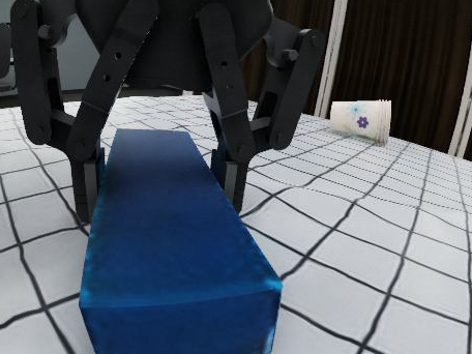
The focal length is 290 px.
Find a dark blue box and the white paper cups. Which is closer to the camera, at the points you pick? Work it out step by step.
Dark blue box: at (152, 317), depth ≈ 5.8 cm
White paper cups: at (357, 122), depth ≈ 43.4 cm
Depths: 5.8 < 43.4
Answer: dark blue box
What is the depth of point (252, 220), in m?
0.167
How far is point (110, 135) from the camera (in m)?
0.285
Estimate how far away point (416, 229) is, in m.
0.179
